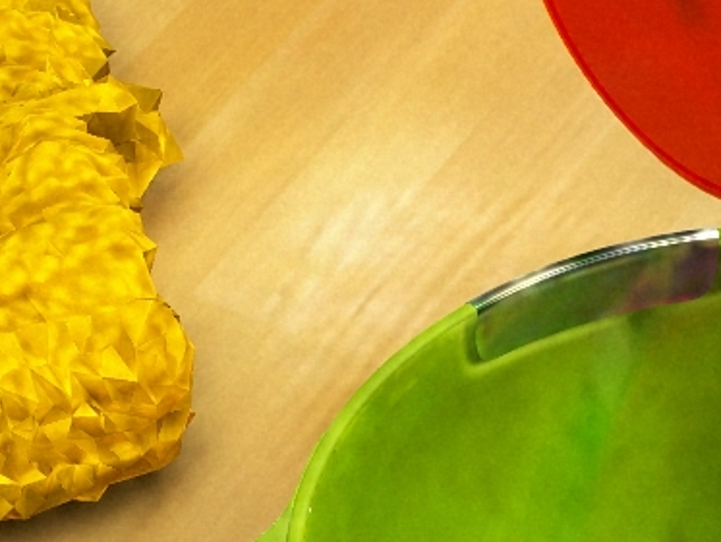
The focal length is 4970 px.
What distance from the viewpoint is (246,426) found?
1023mm

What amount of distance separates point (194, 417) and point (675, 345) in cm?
12.7

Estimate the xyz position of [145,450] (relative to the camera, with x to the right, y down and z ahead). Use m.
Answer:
(-0.043, 0.036, 0.992)

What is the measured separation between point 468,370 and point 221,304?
0.143 metres

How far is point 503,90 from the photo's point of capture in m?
1.111

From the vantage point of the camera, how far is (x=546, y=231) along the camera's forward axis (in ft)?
3.518

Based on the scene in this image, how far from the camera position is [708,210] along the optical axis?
107.8 cm

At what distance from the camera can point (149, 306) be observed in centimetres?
98.2

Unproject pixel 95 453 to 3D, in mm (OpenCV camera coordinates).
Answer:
(-53, 36, 989)

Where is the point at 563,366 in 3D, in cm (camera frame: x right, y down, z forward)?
(3.8, 1.8, 93.4)

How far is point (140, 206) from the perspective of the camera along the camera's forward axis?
3.492 feet

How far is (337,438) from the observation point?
884 mm

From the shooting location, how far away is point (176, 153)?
107.1 centimetres

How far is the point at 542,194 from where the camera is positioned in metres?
1.082
